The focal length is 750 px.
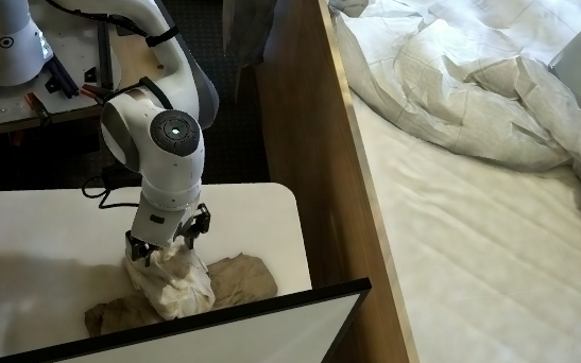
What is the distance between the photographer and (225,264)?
1391 millimetres

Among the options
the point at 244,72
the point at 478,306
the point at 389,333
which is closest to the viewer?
the point at 389,333

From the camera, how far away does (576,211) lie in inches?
71.75

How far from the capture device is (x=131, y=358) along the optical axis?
736mm

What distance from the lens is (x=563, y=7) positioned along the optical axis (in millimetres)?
2136

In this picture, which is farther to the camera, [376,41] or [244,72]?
[244,72]

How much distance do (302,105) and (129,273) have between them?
2.067 feet

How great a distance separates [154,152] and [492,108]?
104.1 cm

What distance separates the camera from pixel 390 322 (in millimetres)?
1229

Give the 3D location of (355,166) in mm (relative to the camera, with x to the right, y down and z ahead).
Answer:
(120, -28, 1384)

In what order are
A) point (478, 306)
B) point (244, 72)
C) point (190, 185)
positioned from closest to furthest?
1. point (190, 185)
2. point (478, 306)
3. point (244, 72)

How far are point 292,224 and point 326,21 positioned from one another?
1.416 ft

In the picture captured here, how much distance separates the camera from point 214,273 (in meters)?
1.37

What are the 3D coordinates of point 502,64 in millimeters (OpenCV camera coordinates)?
(516, -285, 1822)

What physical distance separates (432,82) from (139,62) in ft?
2.31

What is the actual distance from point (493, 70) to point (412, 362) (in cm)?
92.4

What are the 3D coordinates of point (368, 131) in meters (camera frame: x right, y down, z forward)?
(0.192, -0.125, 1.856)

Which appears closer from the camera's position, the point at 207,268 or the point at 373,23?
the point at 207,268

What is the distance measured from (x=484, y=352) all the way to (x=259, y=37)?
1020 millimetres

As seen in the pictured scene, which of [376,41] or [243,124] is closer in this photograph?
[376,41]

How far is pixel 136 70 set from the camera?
1.71 meters

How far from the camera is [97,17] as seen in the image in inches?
41.60

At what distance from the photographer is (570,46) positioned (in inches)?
73.08
